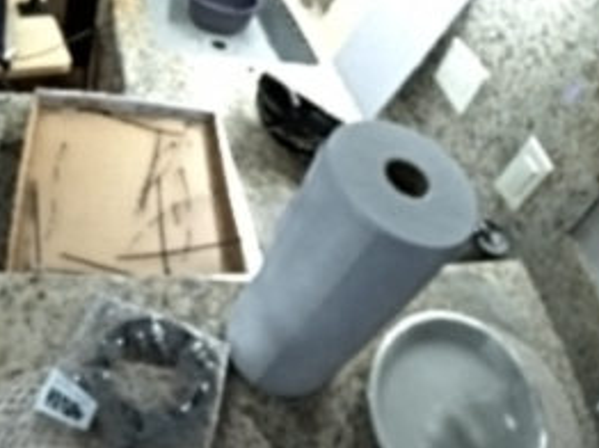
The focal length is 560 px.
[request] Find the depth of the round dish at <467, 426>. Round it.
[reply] About 26 in.
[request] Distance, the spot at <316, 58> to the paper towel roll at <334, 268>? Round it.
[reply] About 39 in.
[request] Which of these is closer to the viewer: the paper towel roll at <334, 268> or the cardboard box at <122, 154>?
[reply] The paper towel roll.
